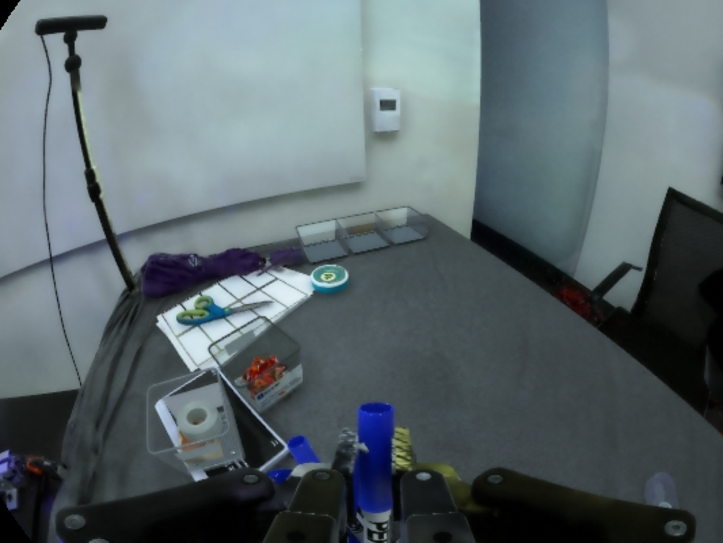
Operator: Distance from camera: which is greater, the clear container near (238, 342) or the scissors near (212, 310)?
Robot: The scissors is further away.
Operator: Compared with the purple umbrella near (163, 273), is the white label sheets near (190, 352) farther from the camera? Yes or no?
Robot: No
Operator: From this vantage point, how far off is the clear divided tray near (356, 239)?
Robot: It's about 71.5 centimeters away.
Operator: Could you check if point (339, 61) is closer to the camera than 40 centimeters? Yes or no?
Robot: No
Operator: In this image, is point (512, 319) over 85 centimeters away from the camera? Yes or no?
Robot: No
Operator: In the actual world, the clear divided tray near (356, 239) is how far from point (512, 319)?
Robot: I get 38.9 centimeters.
